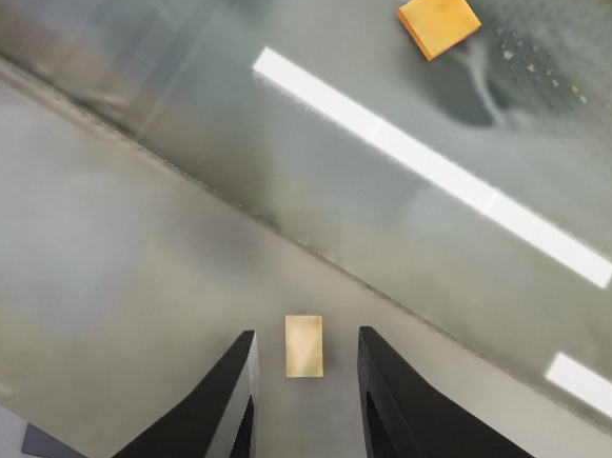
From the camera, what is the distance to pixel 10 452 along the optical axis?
70.4cm

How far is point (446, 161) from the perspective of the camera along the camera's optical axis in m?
0.128

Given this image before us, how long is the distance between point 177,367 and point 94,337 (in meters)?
0.024

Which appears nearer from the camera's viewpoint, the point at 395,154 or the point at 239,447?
the point at 239,447

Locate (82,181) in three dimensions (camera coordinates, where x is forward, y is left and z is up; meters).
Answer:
(0.132, 0.063, 0.013)

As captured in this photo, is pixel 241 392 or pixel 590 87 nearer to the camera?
pixel 241 392

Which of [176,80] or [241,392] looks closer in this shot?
[241,392]

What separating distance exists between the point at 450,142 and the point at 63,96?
0.353 ft

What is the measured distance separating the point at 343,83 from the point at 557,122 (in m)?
0.061

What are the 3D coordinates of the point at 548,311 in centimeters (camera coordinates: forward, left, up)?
(12.7, -6.7, -2.3)

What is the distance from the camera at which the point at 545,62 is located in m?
0.129

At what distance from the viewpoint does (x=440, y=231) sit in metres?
0.128

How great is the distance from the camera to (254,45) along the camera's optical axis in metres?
0.129

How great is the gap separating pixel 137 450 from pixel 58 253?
0.086 metres

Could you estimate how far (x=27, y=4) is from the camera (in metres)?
0.129

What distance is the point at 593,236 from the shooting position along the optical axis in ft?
0.419

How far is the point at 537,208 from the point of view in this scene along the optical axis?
128 millimetres

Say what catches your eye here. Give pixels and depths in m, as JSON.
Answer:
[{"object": "orange block", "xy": [453, 18], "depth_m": 0.126}, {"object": "beige rectangular block", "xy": [304, 339], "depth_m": 0.127}]
